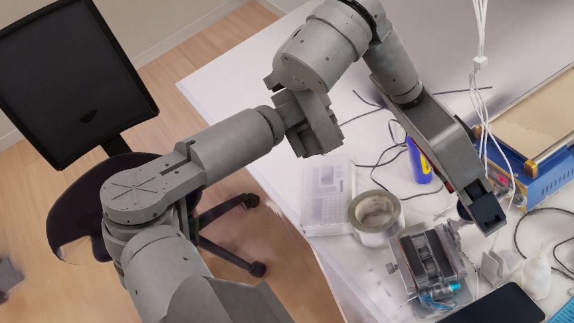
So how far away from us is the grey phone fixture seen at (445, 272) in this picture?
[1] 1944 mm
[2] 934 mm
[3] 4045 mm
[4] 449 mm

2

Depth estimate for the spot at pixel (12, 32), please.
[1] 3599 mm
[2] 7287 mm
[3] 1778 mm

3

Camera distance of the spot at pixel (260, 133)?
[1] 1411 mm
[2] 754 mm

2

